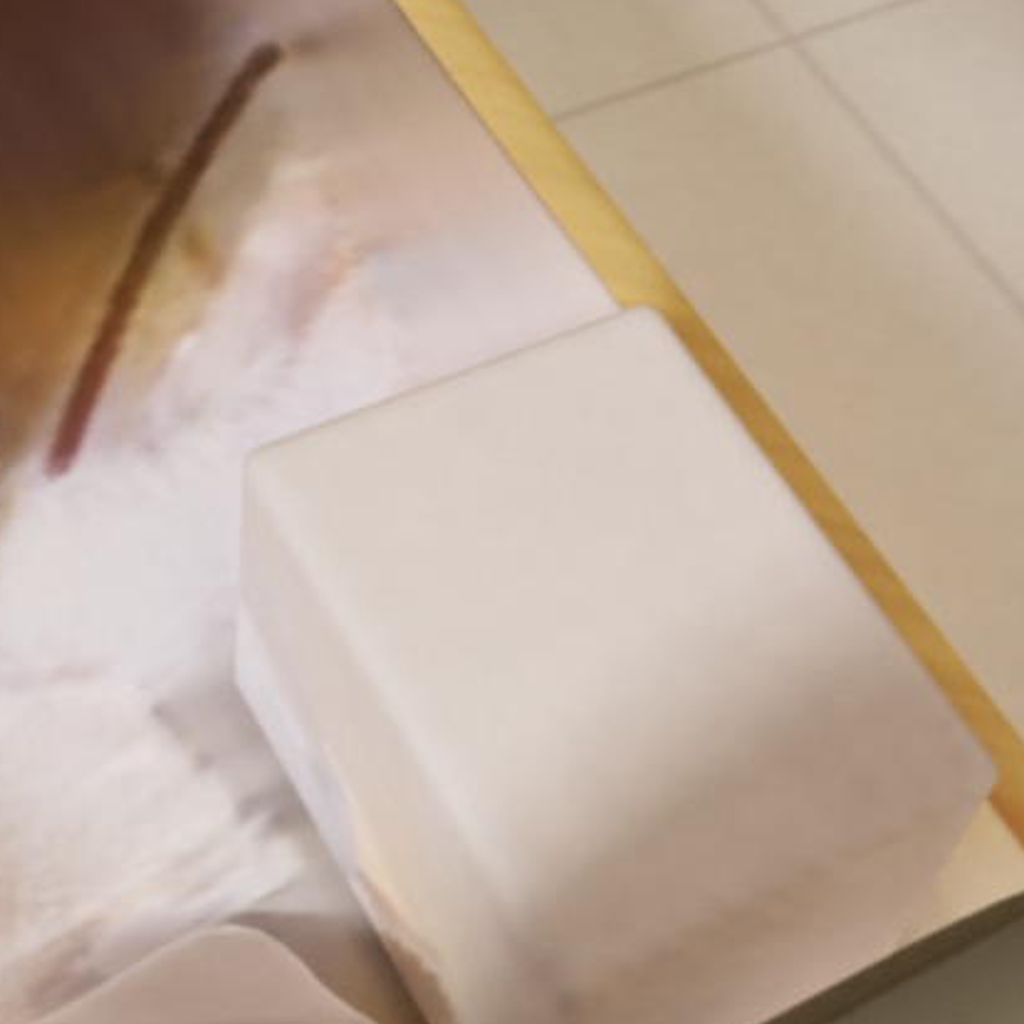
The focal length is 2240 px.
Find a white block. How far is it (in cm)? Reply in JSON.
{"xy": [535, 627], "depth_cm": 43.2}
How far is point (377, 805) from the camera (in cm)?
45.0
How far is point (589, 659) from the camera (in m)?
0.430
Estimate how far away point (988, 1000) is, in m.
0.180
